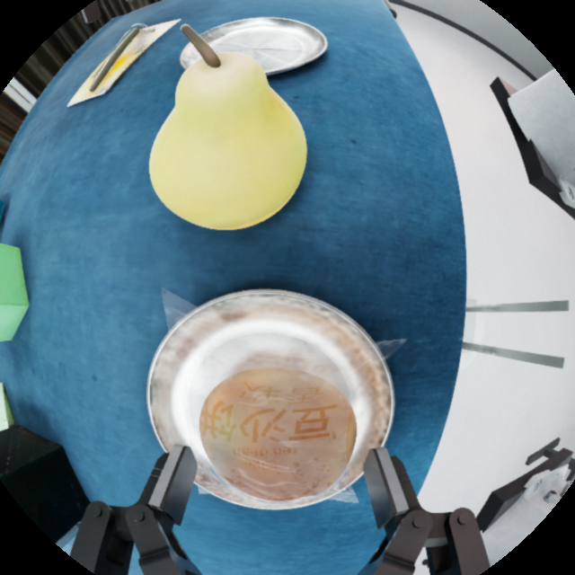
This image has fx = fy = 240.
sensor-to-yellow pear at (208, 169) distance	2.9 in
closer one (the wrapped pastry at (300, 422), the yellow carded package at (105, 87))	the wrapped pastry
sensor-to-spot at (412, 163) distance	5.3 in
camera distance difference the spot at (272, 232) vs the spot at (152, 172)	1.9 in
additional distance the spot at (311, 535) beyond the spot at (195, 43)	2.8 in
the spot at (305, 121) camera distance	5.4 in
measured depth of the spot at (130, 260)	5.1 in
